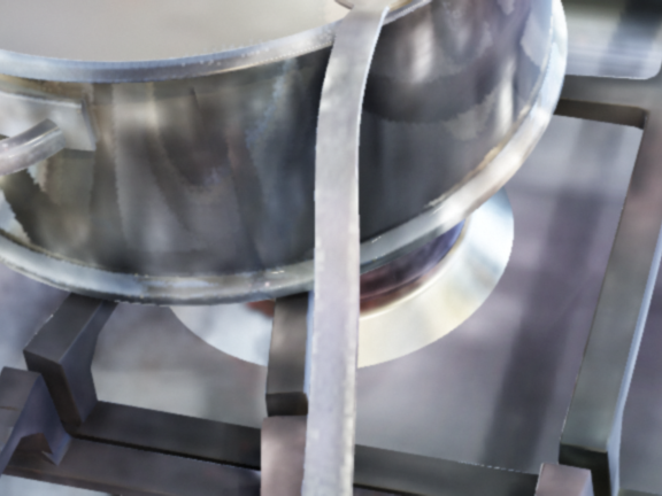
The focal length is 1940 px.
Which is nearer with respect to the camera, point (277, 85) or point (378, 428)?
point (277, 85)

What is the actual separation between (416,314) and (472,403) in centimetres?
3.6

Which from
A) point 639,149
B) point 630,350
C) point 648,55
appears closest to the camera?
point 630,350

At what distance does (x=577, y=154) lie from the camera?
2.169 feet

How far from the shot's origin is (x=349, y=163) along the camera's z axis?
438 mm

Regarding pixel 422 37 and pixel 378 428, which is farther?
pixel 378 428

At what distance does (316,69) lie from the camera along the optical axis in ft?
1.553

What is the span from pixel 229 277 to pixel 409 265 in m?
0.103

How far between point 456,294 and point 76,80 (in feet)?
0.629

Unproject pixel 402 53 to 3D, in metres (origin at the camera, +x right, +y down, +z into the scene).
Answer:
(0.018, -0.049, 0.484)

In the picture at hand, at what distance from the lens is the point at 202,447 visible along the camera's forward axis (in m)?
0.529

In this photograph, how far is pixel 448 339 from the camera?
1.996 ft

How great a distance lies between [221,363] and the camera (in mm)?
611

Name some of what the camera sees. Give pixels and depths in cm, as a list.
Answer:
- long metal utensil (344, 113): 44.1 cm

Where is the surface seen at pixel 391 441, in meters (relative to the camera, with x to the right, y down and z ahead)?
(0.018, 0.058, 0.582)

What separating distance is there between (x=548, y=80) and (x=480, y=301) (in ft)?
0.288

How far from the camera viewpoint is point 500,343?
23.81 inches

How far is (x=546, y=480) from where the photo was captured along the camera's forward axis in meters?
0.473
